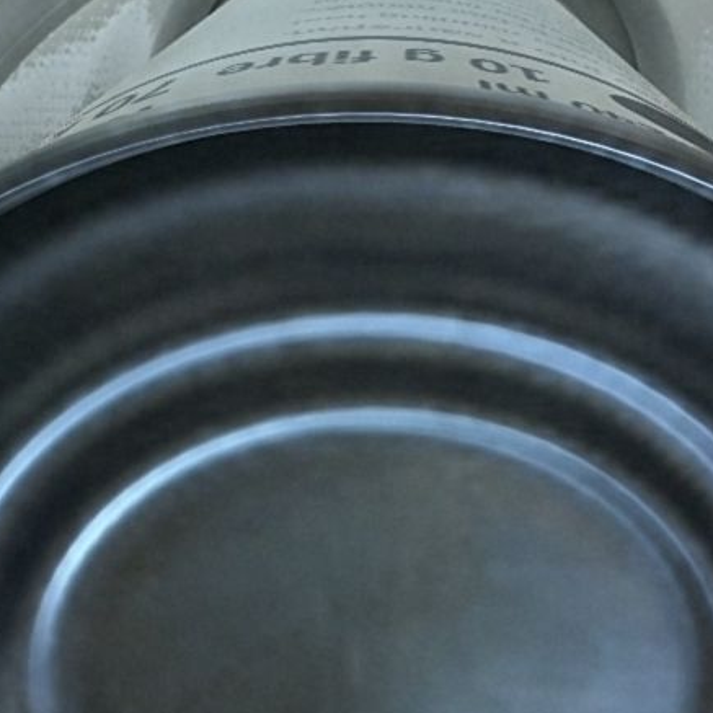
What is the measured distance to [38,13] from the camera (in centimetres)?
6.5

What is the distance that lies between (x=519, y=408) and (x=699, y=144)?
0.66 inches

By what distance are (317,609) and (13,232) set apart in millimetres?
27

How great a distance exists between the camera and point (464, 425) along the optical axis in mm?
52

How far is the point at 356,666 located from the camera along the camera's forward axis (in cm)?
6.0

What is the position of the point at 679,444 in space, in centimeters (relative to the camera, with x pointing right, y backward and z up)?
(1.7, -5.2, -0.5)

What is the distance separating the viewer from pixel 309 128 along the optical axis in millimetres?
45

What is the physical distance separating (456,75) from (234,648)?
0.035 meters

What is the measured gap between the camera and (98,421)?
0.174ft

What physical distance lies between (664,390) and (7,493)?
3.5 cm

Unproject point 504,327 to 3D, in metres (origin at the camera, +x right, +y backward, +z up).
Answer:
(0.007, -0.049, 0.001)

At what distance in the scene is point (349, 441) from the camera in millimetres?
53

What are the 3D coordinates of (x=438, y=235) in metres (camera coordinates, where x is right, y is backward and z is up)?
(0.004, -0.048, 0.006)

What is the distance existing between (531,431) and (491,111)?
0.059ft

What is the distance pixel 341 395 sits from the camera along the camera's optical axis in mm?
51

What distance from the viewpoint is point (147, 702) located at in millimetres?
62

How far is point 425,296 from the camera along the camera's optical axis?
0.048 m
